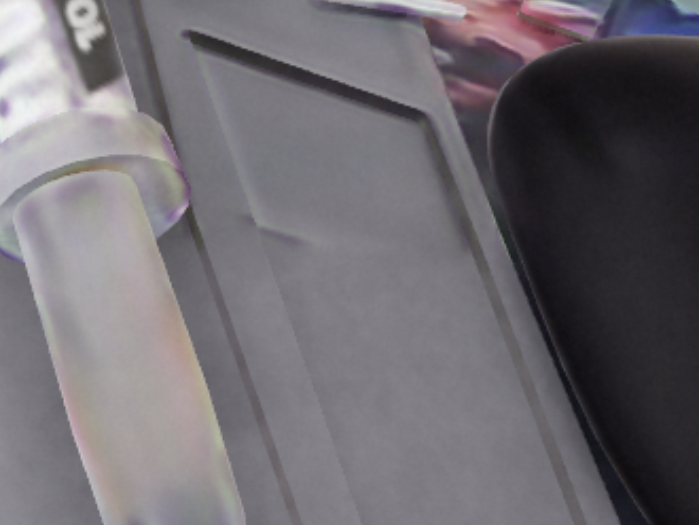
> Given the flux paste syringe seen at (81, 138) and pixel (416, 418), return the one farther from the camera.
Pixel (416, 418) sits farther back.
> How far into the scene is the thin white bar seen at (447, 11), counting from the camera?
I'd say 21.2 centimeters.
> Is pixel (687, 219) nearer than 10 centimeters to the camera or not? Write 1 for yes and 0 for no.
0
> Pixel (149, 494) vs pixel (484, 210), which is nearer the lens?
Pixel (149, 494) is nearer the lens.
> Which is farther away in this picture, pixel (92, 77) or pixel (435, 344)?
Pixel (435, 344) is farther.
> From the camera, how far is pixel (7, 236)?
It's 13.0 centimeters away.
